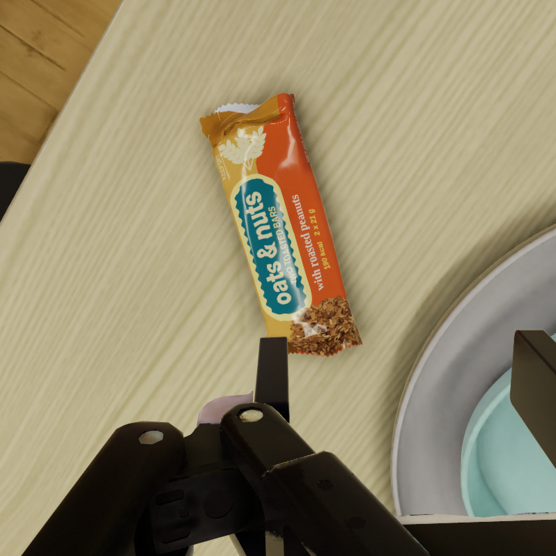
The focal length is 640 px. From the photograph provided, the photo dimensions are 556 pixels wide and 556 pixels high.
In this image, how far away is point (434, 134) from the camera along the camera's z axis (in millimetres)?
283

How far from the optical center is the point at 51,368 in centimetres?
31.7

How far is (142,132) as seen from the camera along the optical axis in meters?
0.284

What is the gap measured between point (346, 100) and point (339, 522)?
224 millimetres

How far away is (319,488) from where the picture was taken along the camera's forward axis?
93mm

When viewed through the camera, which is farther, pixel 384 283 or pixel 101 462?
pixel 384 283

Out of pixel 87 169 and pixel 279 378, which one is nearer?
pixel 279 378

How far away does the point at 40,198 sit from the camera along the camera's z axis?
11.53 inches

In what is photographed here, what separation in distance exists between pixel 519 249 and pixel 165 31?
0.181 m

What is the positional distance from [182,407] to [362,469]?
0.098 m

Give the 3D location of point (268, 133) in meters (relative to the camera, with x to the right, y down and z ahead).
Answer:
(-0.004, -0.061, 0.266)

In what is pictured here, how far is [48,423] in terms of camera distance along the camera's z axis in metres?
0.326

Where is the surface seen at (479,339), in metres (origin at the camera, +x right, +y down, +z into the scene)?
(0.097, 0.030, 0.307)

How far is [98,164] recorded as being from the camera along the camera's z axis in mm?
288

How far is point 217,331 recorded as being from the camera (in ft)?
1.020

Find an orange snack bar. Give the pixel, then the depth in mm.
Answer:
(294,208), 273 mm

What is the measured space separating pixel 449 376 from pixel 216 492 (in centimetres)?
21.7

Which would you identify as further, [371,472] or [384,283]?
[371,472]
